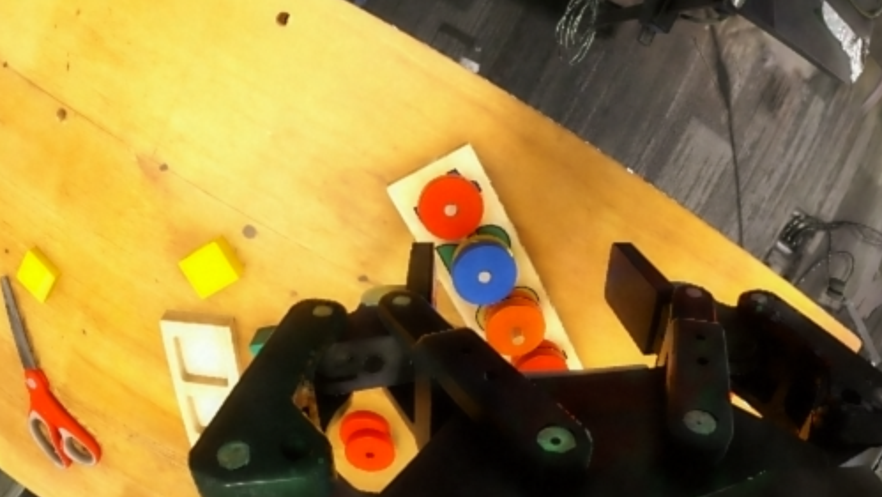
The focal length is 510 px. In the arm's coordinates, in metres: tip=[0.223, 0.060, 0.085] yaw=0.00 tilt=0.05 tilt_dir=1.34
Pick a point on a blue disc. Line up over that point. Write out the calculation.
Blue disc: pixel (506, 269)
Where the gripper would land: (480, 177)
Gap right in the picture ≈ 0.014 m
Gap up in the picture ≈ -0.048 m
Picture right, in the arm's axes = (cos(yaw), sin(yaw)) = (cos(0.00), sin(0.00)) = (1.000, 0.000)
Picture up, in the arm's axes = (-sin(yaw), cos(yaw)) = (0.000, 1.000)
Move = gap right × picture right + gap up × picture up = 0.014 × (1.000, 0.000) + (-0.048) × (0.000, 1.000) = (0.014, -0.048) m
Goal = tip + move = (0.223, 0.060) + (0.014, -0.048) = (0.237, 0.012) m
Distance to move = √(0.014² + (-0.048)²) = 0.050 m
Already lined up (within 0.02 m)? 0.050 ≥ 0.02, so no
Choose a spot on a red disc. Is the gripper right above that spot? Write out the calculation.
Red disc: pixel (435, 193)
Where the gripper would land: (480, 177)
Gap right in the picture ≈ -0.025 m
Gap up in the picture ≈ -0.008 m
Picture right, in the arm's axes = (cos(yaw), sin(yaw)) = (cos(0.00), sin(0.00)) = (1.000, 0.000)
Picture up, in the arm's axes = (-sin(yaw), cos(yaw)) = (0.000, 1.000)
Move = gap right × picture right + gap up × picture up = -0.025 × (1.000, 0.000) + (-0.008) × (0.000, 1.000) = (-0.025, -0.008) m
Goal = tip + move = (0.223, 0.060) + (-0.025, -0.008) = (0.198, 0.052) m
Distance to move = √((-0.025)² + (-0.008)²) = 0.026 m
Lined up (within 0.02 m)? 0.026 ≥ 0.02, so no
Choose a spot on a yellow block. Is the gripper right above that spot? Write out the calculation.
Yellow block: pixel (220, 262)
Where the gripper would land: (480, 177)
Gap right in the picture ≈ -0.156 m
Gap up in the picture ≈ -0.054 m
Picture right, in the arm's axes = (cos(yaw), sin(yaw)) = (cos(0.00), sin(0.00)) = (1.000, 0.000)
Picture up, in the arm's axes = (-sin(yaw), cos(yaw)) = (0.000, 1.000)
Move = gap right × picture right + gap up × picture up = -0.156 × (1.000, 0.000) + (-0.054) × (0.000, 1.000) = (-0.156, -0.054) m
Goal = tip + move = (0.223, 0.060) + (-0.156, -0.054) = (0.067, 0.006) m
Distance to move = √((-0.156)² + (-0.054)²) = 0.165 m
Lined up (within 0.02 m)? 0.165 ≥ 0.02, so no
